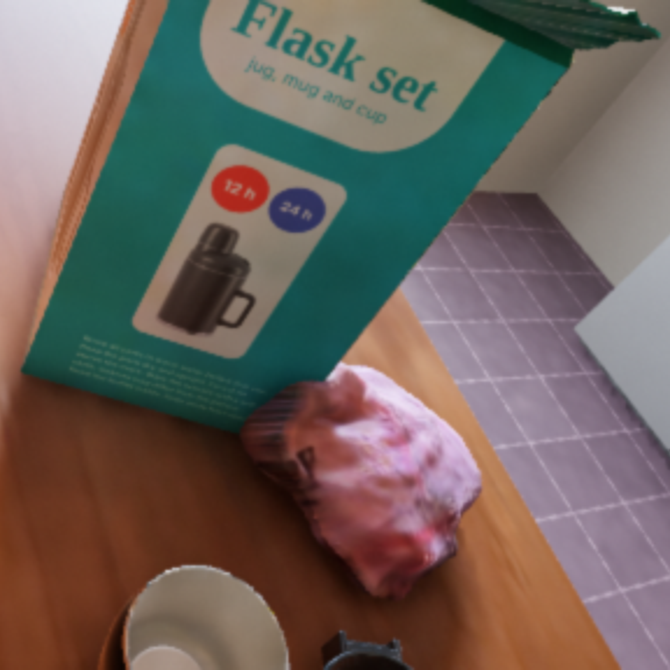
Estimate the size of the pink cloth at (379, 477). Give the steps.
Physical size ≈ 12.6 cm
Opposite edges: (301, 381), (447, 560)
Apparent size = sqrt((447 - 301)^2 + (560 - 381)^2) = 231 px
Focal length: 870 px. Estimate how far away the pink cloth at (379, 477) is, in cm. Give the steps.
Distance from the camera = focal length * physical size / apparent size = 870 * 12.6 / 231 = 47.5 cm
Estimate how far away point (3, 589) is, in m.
0.397
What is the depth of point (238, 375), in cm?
47.7
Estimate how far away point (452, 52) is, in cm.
33.7
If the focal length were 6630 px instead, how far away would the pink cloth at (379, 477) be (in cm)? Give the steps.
Distance from the camera = focal length * physical size / apparent size = 6630 * 12.6 / 231 = 361.6 cm
